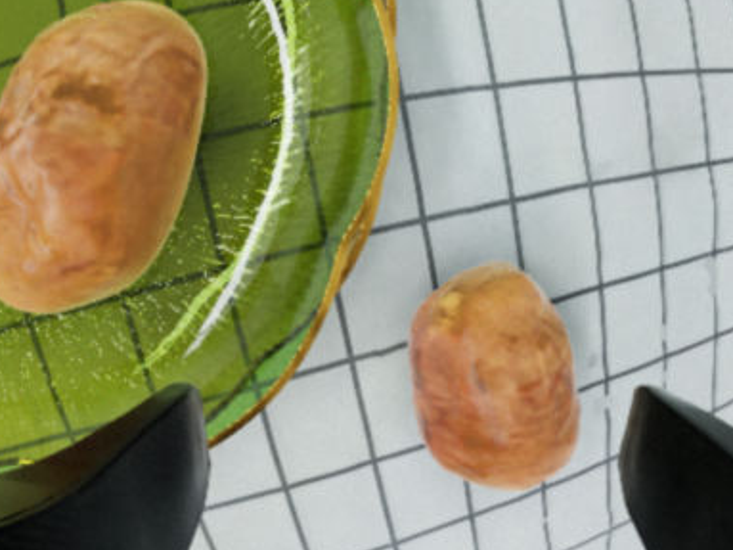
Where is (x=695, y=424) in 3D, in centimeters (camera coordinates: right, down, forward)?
(5.5, 2.5, 8.5)

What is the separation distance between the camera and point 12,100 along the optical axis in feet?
0.38

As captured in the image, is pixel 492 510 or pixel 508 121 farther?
pixel 492 510

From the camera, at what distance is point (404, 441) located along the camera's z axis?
9.48 inches

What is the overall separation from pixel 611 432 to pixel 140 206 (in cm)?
24.5

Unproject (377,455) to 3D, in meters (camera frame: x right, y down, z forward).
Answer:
(0.004, 0.076, 0.239)

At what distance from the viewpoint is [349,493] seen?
239 millimetres

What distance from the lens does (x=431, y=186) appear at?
22.4 cm

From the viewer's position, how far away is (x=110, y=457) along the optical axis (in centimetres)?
7.6

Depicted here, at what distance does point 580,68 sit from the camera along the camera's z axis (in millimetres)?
231

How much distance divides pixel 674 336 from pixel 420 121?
0.17 meters

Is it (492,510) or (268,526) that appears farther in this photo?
(492,510)

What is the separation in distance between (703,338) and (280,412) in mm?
222

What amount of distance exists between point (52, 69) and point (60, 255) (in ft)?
0.14

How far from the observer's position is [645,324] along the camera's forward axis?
0.864 feet

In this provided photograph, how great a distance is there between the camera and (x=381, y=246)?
224 mm

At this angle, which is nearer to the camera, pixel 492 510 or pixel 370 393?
pixel 370 393
